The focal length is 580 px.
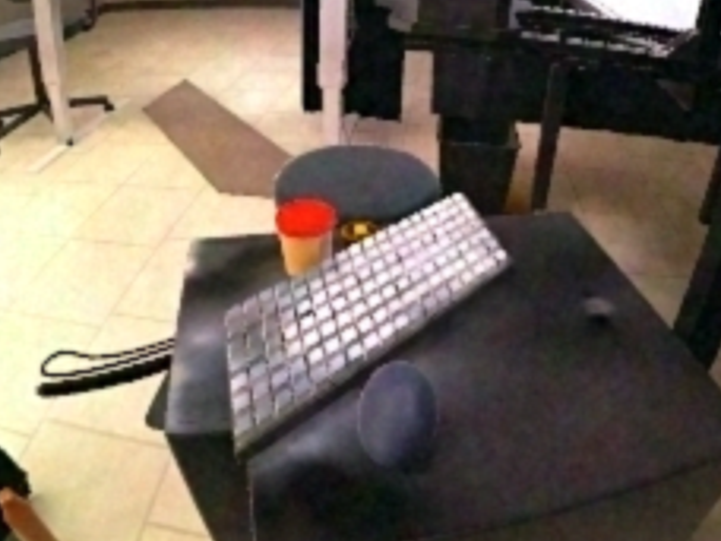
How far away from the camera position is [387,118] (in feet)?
7.766

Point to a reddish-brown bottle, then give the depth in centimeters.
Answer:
(26,529), 72.4 centimeters

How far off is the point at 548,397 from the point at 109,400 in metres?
0.958

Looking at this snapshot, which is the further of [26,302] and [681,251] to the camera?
[681,251]

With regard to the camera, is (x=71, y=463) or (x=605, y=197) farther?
(x=605, y=197)

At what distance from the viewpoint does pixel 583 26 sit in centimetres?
53.9

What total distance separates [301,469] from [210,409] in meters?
0.099

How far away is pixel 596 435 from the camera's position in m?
0.431

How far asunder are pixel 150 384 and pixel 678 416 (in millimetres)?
1024

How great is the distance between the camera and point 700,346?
0.588 metres

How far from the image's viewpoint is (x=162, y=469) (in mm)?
984

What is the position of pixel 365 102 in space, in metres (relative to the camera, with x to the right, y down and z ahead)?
(0.010, -0.698, 2.343)

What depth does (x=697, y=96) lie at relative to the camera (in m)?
0.406

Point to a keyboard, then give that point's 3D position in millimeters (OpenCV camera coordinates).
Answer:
[279,343], at (-70, 62, 491)

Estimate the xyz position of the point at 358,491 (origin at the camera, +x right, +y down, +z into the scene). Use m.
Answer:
(-0.005, 0.161, 0.400)

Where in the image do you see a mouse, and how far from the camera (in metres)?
[409,403], 0.421 metres

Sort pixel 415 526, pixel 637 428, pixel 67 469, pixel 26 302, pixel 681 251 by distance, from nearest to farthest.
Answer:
pixel 415 526, pixel 637 428, pixel 67 469, pixel 26 302, pixel 681 251

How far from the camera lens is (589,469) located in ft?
1.324

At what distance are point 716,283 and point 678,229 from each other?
1.305 metres

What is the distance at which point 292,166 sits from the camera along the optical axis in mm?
918
